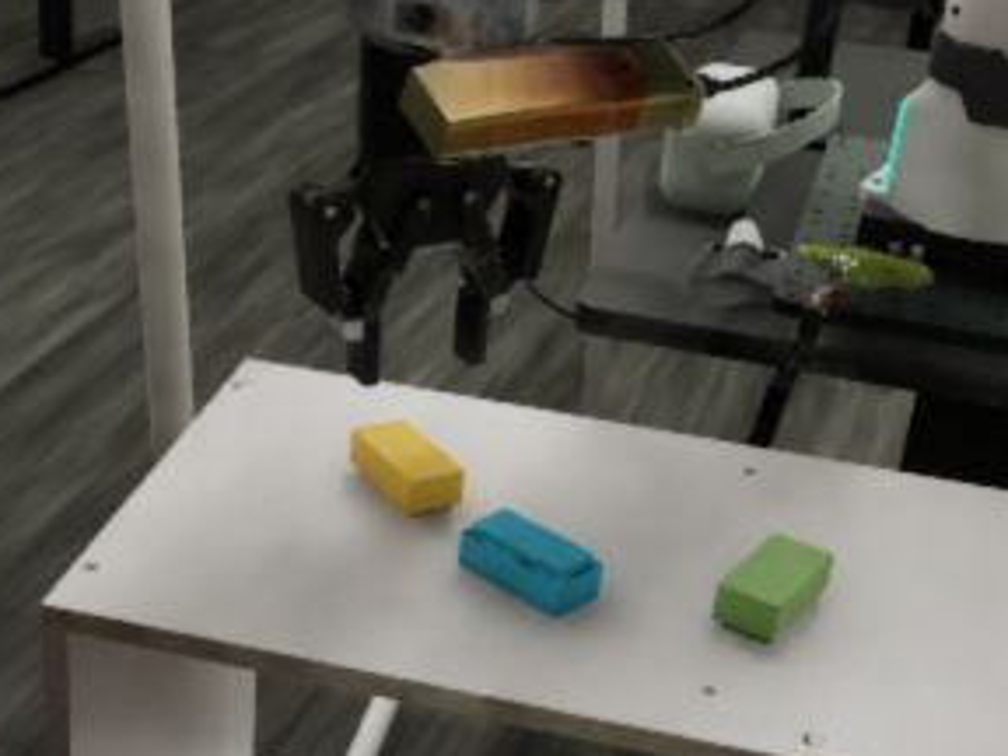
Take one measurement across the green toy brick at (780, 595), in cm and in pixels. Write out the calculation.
Real span ≈ 3.7 cm
Opposite edges: (745, 560), (801, 615)
Span in pixels = √((801 − 745)² + (615 − 560)²) = 78 px
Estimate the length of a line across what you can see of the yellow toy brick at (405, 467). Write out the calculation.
Real span ≈ 3.8 cm
Opposite edges: (382, 493), (429, 441)
Span in pixels = √((429 − 382)² + (493 − 441)²) = 70 px
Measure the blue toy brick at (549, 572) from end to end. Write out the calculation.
Real span ≈ 7.4 cm
Opposite edges: (462, 529), (598, 597)
Span in pixels = √((598 − 462)² + (597 − 529)²) = 152 px
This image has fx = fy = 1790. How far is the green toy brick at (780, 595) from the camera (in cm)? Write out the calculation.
Distance = focal length × real span ÷ span in pixels = 1790 × 3.7 ÷ 78 = 84.9 cm
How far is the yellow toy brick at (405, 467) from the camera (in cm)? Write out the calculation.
Distance = focal length × real span ÷ span in pixels = 1790 × 3.8 ÷ 70 = 97.2 cm
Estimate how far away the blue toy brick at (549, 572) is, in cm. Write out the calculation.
Distance = focal length × real span ÷ span in pixels = 1790 × 7.4 ÷ 152 = 87.1 cm
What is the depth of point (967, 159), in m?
1.348
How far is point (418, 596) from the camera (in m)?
0.854
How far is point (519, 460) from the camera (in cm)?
98.7
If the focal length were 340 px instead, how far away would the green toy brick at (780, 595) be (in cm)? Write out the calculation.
Distance = focal length × real span ÷ span in pixels = 340 × 3.7 ÷ 78 = 16.1 cm
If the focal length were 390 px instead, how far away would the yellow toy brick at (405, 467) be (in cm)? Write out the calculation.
Distance = focal length × real span ÷ span in pixels = 390 × 3.8 ÷ 70 = 21.2 cm
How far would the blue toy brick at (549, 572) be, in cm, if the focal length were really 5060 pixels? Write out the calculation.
Distance = focal length × real span ÷ span in pixels = 5060 × 7.4 ÷ 152 = 246.3 cm
